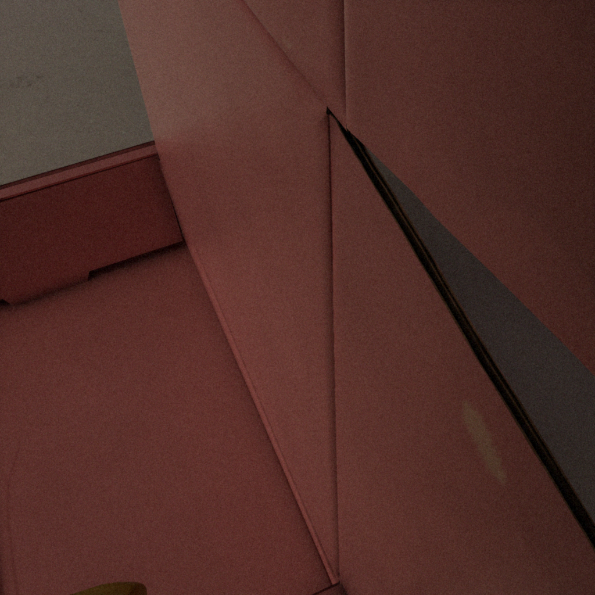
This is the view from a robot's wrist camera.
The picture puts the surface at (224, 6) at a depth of 7 centimetres.
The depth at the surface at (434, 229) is 24 centimetres.
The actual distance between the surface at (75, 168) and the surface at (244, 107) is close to 15 centimetres.
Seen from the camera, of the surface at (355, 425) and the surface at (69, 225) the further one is the surface at (69, 225).
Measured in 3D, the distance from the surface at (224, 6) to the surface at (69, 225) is 16 centimetres.
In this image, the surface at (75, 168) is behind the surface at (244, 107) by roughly 14 centimetres.
